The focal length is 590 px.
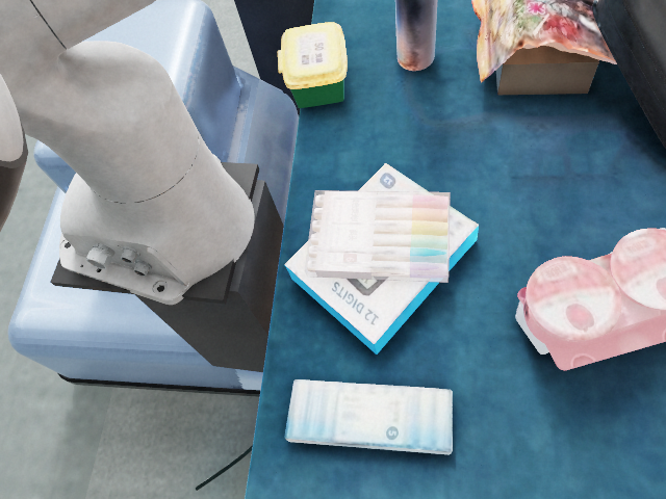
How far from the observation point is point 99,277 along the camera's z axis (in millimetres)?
632

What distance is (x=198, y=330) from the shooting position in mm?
772

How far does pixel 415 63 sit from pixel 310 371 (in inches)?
15.23

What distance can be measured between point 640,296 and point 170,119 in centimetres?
39.9

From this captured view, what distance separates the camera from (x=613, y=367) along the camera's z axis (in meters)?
0.534

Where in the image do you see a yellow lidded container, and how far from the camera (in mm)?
[314, 55], 677 mm

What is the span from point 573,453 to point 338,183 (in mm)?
353

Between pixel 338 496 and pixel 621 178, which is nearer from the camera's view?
pixel 338 496

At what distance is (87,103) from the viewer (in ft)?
1.355

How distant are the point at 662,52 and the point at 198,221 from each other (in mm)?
468

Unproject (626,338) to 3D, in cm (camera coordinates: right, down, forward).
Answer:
(24.2, 7.3, 49.3)

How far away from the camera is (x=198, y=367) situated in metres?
1.016

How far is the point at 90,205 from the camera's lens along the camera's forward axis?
563 mm

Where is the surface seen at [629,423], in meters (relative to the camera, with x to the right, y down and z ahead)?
(0.253, 0.149, 0.511)

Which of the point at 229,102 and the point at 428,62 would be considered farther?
the point at 229,102

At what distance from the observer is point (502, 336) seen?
1.835ft

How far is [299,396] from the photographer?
0.540 metres

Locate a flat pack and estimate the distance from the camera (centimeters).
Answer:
(384,421), 52.0 centimeters

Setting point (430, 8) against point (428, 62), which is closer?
point (430, 8)
